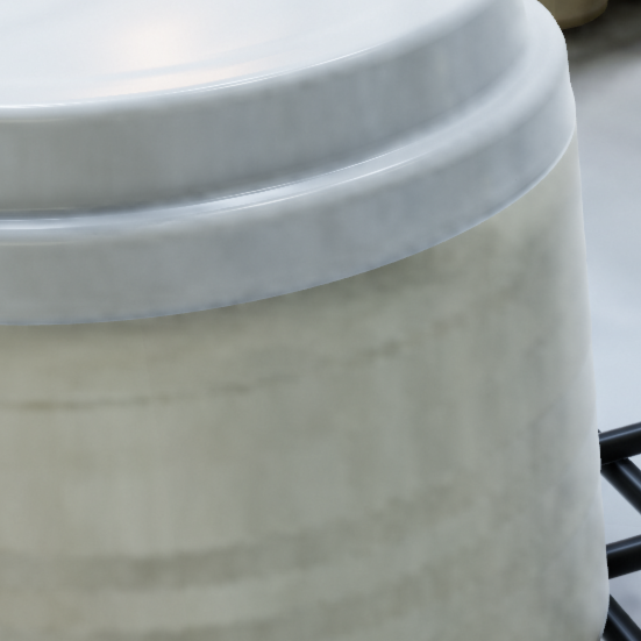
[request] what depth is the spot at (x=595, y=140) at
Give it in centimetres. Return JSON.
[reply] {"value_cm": 45.6}
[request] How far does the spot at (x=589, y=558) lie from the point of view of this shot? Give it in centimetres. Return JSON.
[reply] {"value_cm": 24.1}
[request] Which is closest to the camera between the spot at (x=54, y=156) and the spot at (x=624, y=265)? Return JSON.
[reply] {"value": "spot at (x=54, y=156)"}
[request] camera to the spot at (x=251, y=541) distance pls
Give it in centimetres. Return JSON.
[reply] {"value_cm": 20.7}
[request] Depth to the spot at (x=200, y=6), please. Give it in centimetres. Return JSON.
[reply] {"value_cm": 22.0}
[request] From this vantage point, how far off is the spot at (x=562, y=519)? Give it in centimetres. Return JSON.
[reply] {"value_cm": 23.2}
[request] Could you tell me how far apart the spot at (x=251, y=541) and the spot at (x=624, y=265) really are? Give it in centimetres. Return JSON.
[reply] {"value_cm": 20.4}
